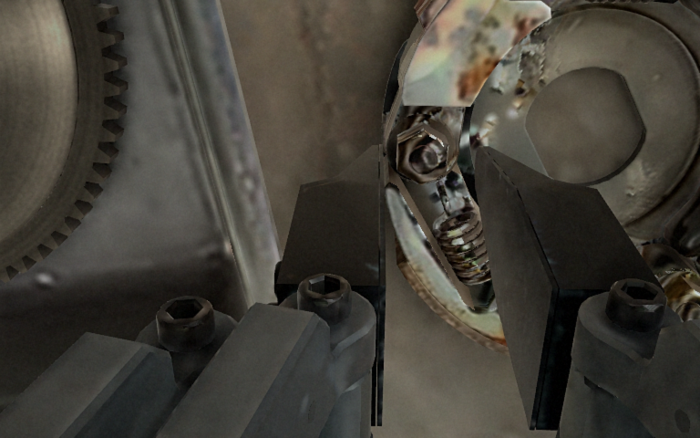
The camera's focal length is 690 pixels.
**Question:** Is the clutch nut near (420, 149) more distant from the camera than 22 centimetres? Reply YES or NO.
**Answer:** NO.

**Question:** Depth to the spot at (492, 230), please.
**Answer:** 11.1 centimetres.

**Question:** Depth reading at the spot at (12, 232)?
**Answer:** 16.6 centimetres.

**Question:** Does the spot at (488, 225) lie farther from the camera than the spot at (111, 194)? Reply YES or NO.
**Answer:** NO.

